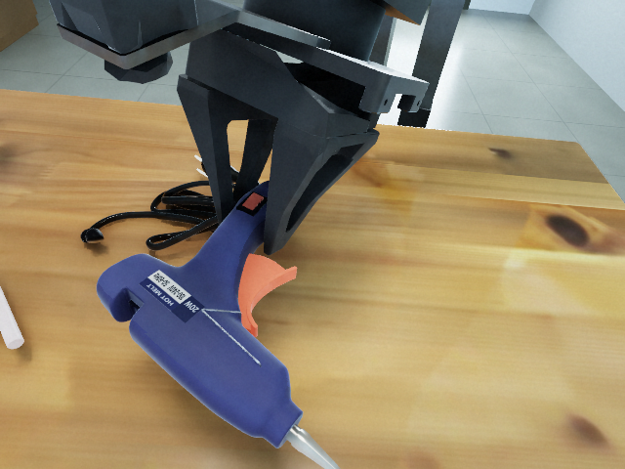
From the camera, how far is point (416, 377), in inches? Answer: Looks like 8.7 inches.
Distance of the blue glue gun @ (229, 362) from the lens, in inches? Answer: Maybe 5.7 inches.
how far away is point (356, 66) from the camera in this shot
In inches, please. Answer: Estimated at 5.2 inches.
